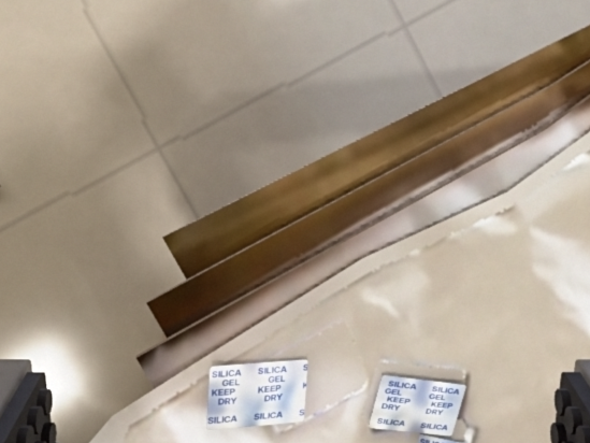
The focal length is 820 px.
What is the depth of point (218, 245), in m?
0.39
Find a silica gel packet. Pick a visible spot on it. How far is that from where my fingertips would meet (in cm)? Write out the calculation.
Where the fingertips would meet: pixel (302, 418), depth ≈ 10.9 cm
Silica gel packet: pixel (240, 395), depth ≈ 36.2 cm
Forward = object depth − fingertip depth = 36.2 − 10.9 = 25.3 cm
Right of the fingertips ≈ -2.3 cm
Down from the fingertips ≈ 5.4 cm
Total distance = √(forward² + right² + down²) = √(25.3² + (-2.3)² + 5.4²) = 26.0 cm
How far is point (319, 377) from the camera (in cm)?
37.4
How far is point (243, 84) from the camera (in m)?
0.88
